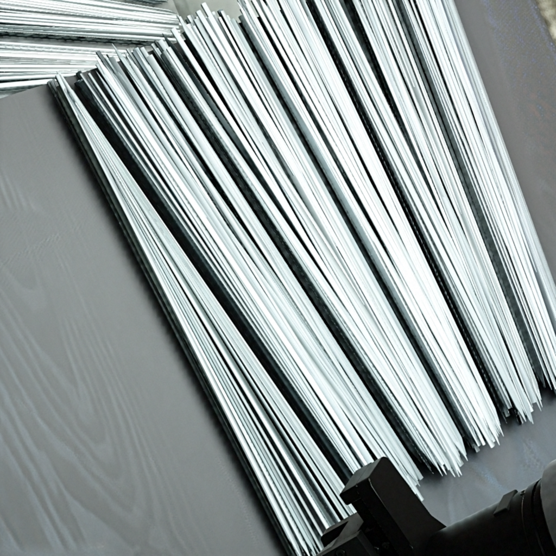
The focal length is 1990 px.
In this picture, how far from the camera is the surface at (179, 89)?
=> 1.24 m
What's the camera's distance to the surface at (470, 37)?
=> 1.38 m
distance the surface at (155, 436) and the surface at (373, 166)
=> 0.24 m
